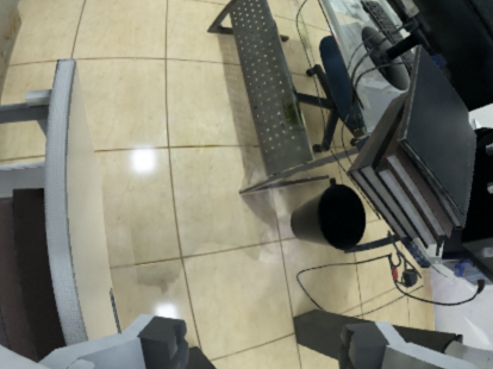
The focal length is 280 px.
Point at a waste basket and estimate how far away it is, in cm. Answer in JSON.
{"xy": [309, 223], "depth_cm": 117.6}
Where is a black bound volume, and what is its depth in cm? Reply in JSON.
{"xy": [430, 120], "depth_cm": 43.4}
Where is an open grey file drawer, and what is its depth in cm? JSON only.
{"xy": [67, 150], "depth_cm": 12.3}
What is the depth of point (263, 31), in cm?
104.2
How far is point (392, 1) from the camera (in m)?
0.606
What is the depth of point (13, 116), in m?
0.121
